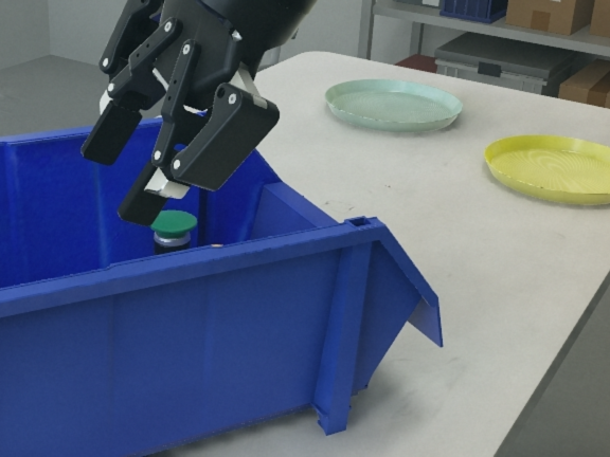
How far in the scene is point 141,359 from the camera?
0.638 meters

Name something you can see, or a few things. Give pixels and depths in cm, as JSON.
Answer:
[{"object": "yellow plate", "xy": [575, 172], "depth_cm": 122.8}, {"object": "light green plate", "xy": [351, 106], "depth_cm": 140.7}]

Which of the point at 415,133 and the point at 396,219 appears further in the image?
the point at 415,133

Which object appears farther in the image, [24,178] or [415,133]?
[415,133]

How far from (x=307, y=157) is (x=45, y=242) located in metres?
0.482

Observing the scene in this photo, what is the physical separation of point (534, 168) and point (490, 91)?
1.041 feet

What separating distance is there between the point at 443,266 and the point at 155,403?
408 millimetres

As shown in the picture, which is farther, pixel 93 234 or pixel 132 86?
pixel 93 234

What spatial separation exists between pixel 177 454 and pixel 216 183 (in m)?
0.252

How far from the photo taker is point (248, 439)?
720 millimetres

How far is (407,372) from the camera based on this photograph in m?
0.812

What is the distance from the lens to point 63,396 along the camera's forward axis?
2.028ft

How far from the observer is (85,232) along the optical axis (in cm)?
82.2

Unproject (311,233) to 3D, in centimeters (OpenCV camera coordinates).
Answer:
(0.4, 0.3, 65.4)

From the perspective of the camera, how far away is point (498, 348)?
2.805ft

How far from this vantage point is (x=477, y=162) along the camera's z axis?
4.097ft

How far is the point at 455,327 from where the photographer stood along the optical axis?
88.2cm

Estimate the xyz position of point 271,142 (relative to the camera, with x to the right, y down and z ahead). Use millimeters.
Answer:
(-42, -108, 1268)
